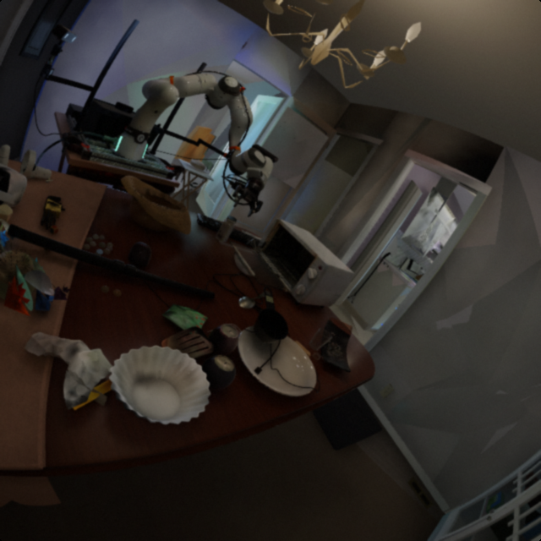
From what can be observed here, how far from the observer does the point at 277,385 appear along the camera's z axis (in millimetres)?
556

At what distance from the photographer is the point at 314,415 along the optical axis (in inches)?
63.35

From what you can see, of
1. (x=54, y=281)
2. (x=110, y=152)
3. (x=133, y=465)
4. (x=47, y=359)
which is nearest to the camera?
(x=133, y=465)

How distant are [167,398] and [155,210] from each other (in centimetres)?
56.7

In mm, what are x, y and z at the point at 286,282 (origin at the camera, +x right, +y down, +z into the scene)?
(62, 48, 1034)

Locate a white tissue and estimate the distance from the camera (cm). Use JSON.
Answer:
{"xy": [96, 363], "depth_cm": 29.4}

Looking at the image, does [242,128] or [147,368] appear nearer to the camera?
[147,368]

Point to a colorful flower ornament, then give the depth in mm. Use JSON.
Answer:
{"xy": [30, 276], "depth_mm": 271}

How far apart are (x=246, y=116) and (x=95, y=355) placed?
3.909 feet

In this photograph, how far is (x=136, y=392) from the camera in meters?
0.354

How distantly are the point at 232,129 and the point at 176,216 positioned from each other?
2.099 feet

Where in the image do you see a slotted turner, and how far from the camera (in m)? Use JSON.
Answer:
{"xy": [169, 342], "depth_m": 0.478}

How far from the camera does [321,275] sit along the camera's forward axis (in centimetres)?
91.4

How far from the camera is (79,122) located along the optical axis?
90.3 centimetres

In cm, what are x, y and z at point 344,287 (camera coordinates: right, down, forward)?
(30.6, 7.2, 105.8)

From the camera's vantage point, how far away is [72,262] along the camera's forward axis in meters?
0.487

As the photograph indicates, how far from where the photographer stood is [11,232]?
0.369 m

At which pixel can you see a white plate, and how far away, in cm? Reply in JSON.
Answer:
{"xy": [256, 352], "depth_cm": 61.9}

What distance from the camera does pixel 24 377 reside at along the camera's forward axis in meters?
0.240

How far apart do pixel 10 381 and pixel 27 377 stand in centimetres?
3.0

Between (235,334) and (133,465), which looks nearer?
(133,465)

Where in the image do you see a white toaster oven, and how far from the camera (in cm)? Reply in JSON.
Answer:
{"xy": [298, 270], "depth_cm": 126.0}
